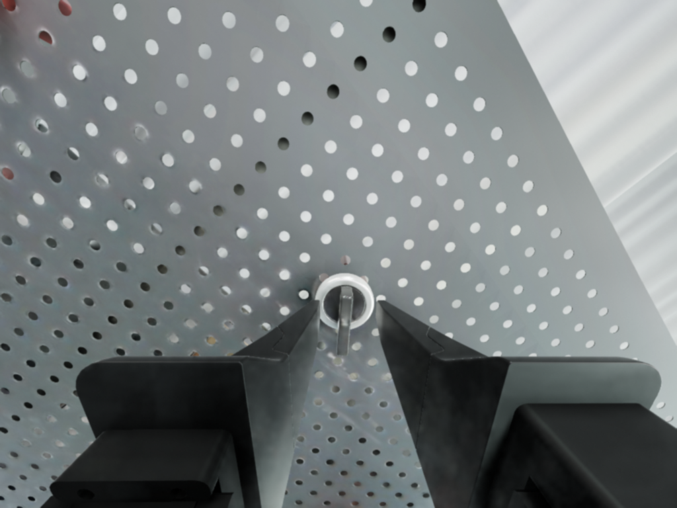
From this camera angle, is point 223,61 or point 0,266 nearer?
point 223,61

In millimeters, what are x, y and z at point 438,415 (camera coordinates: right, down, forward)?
(27, 43, 54)

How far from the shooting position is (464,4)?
0.084 m

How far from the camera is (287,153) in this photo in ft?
0.321

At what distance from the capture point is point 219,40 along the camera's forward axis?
0.282 feet

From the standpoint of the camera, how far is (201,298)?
0.385ft

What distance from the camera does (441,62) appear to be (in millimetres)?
89

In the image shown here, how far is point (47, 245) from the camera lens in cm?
10.8

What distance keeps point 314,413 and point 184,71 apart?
0.205m

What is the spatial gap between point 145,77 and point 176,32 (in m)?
0.024

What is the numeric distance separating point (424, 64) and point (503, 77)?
0.037 meters

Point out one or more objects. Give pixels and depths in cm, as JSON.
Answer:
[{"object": "rotary switch", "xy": [346, 310], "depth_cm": 9.9}]

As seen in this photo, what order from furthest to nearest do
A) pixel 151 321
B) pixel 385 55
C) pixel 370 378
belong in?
pixel 151 321, pixel 370 378, pixel 385 55

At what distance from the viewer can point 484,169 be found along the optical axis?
10.0cm

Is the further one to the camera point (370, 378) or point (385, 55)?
point (370, 378)

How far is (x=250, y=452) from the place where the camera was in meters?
0.039

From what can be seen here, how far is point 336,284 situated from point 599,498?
0.092m

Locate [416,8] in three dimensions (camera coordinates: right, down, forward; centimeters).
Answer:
(3.4, -10.6, 8.7)
